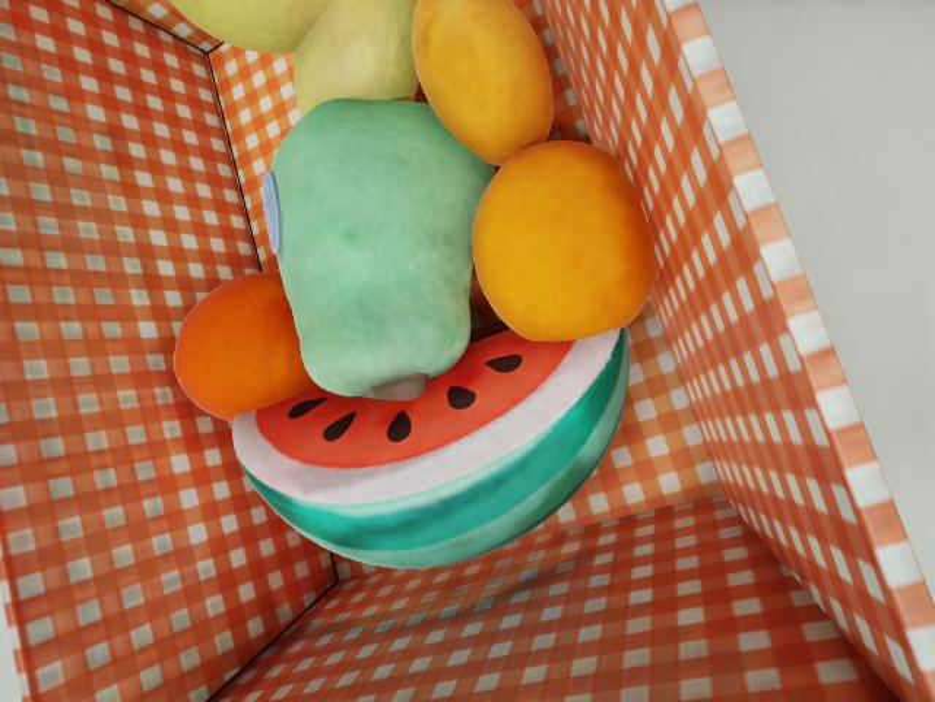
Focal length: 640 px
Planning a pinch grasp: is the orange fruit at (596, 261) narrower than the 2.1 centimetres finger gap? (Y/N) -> N
